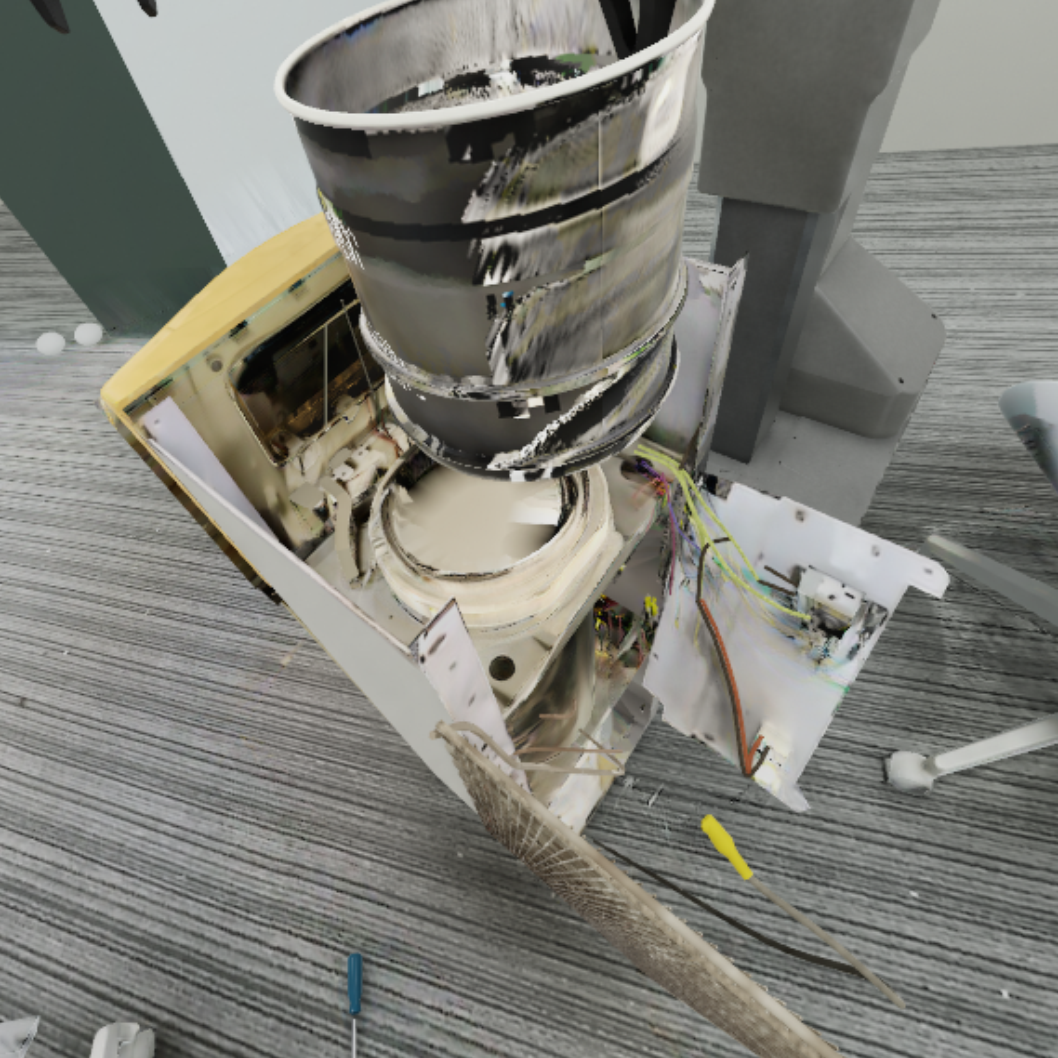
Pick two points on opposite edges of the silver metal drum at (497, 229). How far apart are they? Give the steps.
Real size ≈ 13.1 cm
Edges: (353, 282), (693, 160)
Size in the image = sqrt((693 - 353)^2 + (282 - 160)^2) = 361 px
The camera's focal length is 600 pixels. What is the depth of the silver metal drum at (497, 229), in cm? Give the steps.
Distance from the camera = focal length * real size / size in the image = 600 * 13.1 / 361 = 21.8 cm
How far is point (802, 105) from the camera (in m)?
0.617
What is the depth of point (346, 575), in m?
0.506
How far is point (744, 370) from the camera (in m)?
0.912
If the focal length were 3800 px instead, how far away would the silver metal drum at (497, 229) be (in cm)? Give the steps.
Distance from the camera = focal length * real size / size in the image = 3800 * 13.1 / 361 = 137.9 cm
